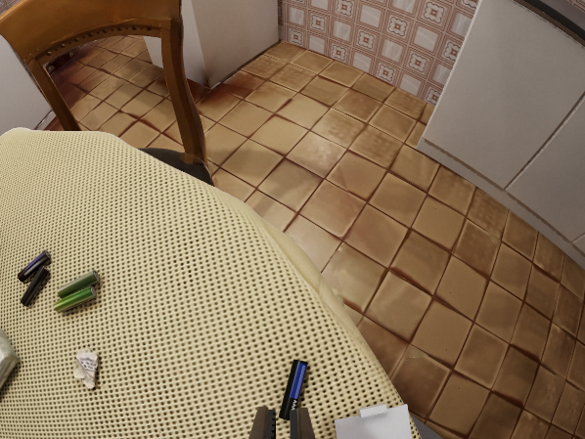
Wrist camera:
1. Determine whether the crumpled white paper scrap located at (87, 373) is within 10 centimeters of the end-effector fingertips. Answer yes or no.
no
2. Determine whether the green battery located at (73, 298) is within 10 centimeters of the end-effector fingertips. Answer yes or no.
no
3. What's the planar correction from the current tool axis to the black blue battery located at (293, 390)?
right 0.6 centimeters, down 2.2 centimeters
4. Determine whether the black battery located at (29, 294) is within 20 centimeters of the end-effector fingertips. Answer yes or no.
no
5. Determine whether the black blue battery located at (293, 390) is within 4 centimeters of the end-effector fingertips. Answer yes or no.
no
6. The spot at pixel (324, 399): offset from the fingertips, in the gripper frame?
right 2.8 centimeters, down 3.4 centimeters, forward 7.9 centimeters
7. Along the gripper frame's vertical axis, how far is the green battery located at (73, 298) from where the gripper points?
up 2.7 centimeters
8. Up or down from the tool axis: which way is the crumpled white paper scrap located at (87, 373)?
down
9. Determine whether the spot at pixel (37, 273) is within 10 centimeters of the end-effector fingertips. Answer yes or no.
no
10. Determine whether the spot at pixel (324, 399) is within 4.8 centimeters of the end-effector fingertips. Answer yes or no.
no
